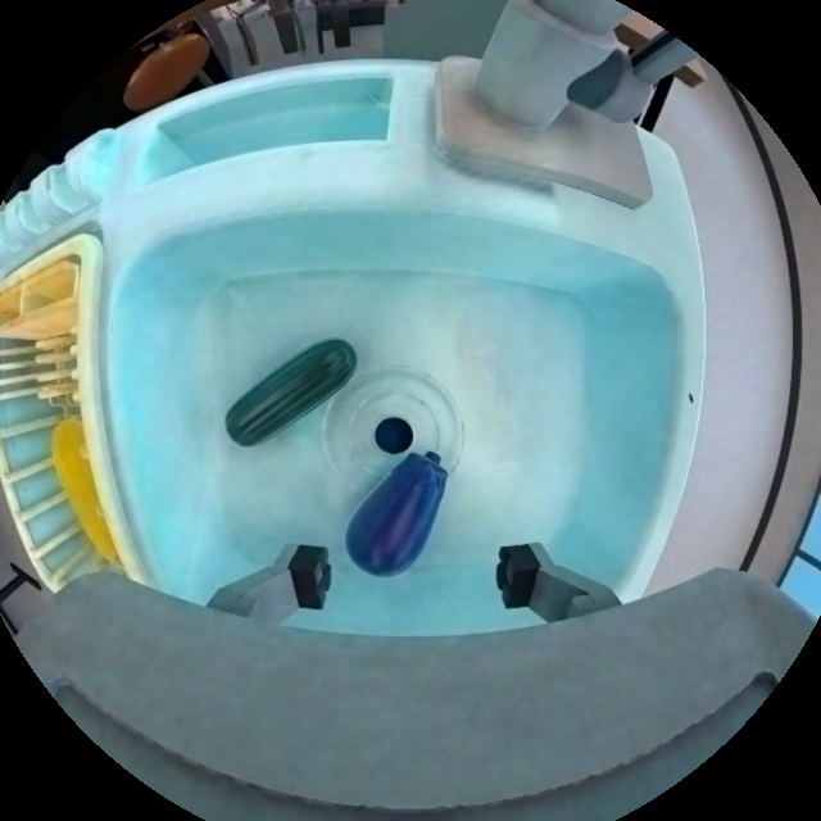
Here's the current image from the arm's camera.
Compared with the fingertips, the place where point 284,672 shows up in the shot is lower.
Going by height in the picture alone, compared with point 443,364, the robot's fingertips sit lower.
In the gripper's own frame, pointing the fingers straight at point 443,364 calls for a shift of 1.4 cm right and 6.8 cm up.
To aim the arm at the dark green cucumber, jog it 5.4 cm left and 5.1 cm up.
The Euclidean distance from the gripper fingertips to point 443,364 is 8.6 cm.
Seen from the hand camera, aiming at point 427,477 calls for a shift up.
